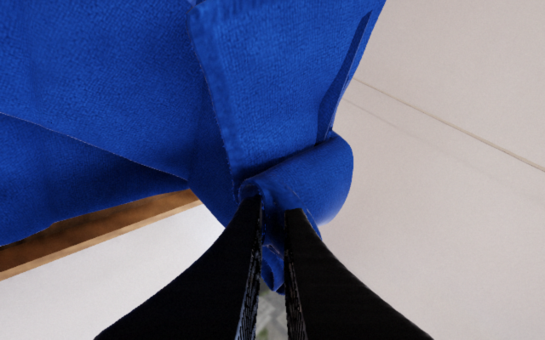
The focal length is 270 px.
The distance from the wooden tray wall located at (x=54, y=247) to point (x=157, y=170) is 90 mm.
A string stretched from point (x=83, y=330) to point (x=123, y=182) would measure 233 mm.
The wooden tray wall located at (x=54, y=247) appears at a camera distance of 188 mm.
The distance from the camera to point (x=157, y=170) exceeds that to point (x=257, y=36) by 97 mm.
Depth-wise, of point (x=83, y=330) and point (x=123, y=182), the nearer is point (x=123, y=182).
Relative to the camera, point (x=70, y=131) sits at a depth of 140 mm.
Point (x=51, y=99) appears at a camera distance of 130 mm.
